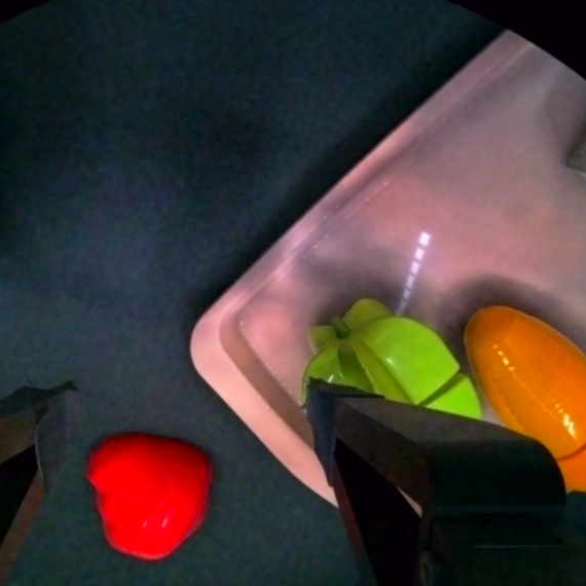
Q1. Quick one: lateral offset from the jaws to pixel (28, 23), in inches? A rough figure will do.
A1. 2 inches to the left

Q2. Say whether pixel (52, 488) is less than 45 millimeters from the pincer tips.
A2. no

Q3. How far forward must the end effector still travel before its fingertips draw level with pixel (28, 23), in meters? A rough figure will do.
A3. 0.03 meters

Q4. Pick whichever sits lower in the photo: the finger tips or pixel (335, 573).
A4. pixel (335, 573)

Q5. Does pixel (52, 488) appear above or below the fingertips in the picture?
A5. below

